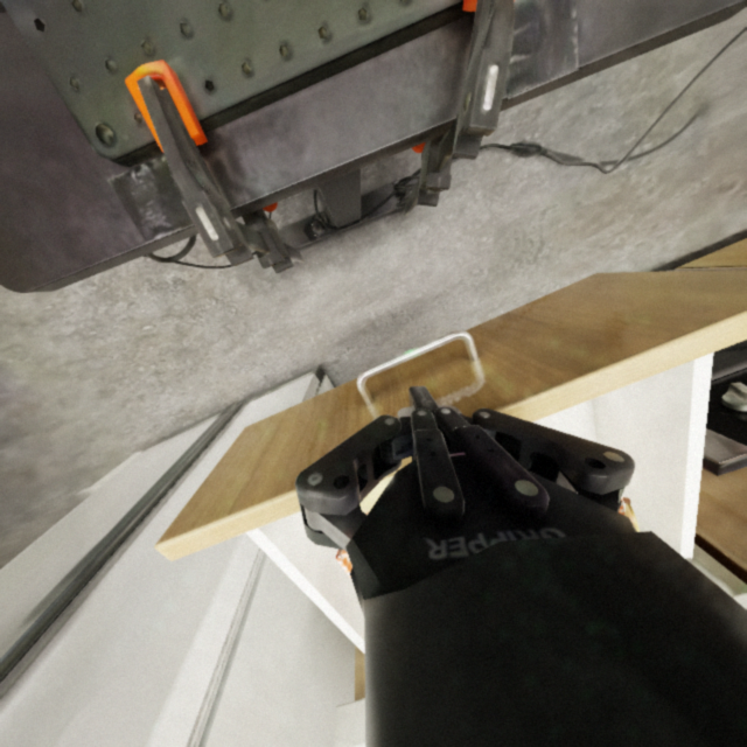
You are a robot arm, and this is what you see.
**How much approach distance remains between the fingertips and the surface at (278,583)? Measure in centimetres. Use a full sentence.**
To be level with the surface at (278,583), the gripper must still advance 8.4 centimeters.

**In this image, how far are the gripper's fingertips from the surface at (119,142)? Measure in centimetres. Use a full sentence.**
The surface at (119,142) is located 26.1 centimeters from the end effector's fingertips.

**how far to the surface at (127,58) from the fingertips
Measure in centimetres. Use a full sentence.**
The straight-line distance between the gripper tips and the surface at (127,58) is 27.5 centimeters.

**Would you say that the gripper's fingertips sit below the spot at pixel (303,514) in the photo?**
No.

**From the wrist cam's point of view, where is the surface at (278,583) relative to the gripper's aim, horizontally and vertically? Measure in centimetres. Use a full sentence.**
Pointing the fingers straight at the surface at (278,583) calls for a shift of 16.9 centimeters to the left and 33.6 centimeters down.

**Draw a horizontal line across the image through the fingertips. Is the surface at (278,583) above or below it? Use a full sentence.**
The surface at (278,583) appears below the fingertips in the image.

